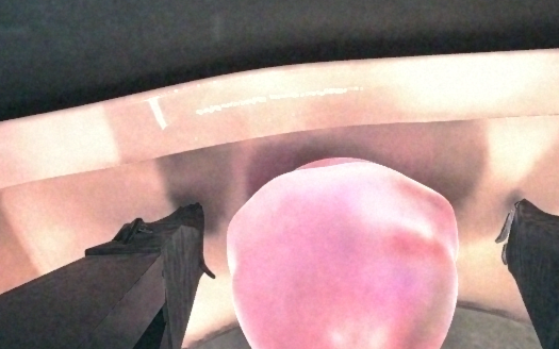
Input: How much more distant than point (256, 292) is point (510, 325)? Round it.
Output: 2 inches
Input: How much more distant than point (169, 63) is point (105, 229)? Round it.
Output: 1 inch
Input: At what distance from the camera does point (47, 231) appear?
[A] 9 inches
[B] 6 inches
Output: [B] 6 inches
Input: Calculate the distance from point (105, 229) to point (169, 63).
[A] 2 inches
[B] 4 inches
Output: [A] 2 inches
